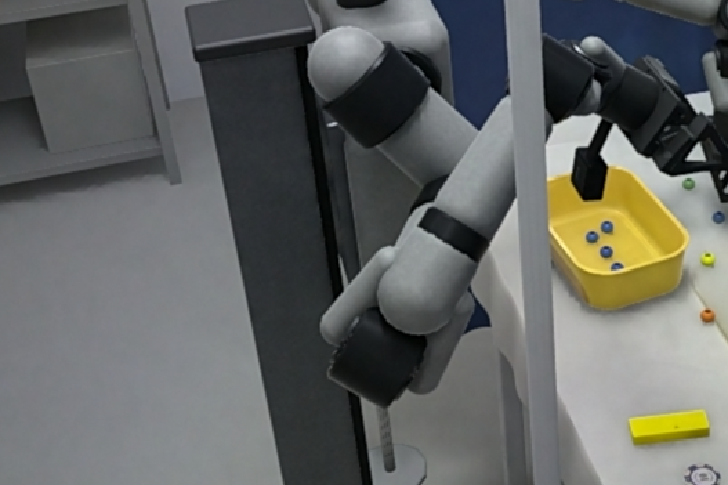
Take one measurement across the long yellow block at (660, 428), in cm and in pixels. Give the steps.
Physical span ≈ 9.1 cm
Opposite edges: (629, 432), (708, 423)
Span in pixels = √((708 - 629)² + (432 - 423)²) = 80 px
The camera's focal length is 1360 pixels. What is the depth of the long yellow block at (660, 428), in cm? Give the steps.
Distance from the camera = focal length · physical span / span in pixels = 1360 · 9.1 / 80 = 154.7 cm
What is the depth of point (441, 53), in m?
1.413
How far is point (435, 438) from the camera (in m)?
2.637
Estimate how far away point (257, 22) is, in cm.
141.9
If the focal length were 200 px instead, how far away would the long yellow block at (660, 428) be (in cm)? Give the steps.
Distance from the camera = focal length · physical span / span in pixels = 200 · 9.1 / 80 = 22.8 cm
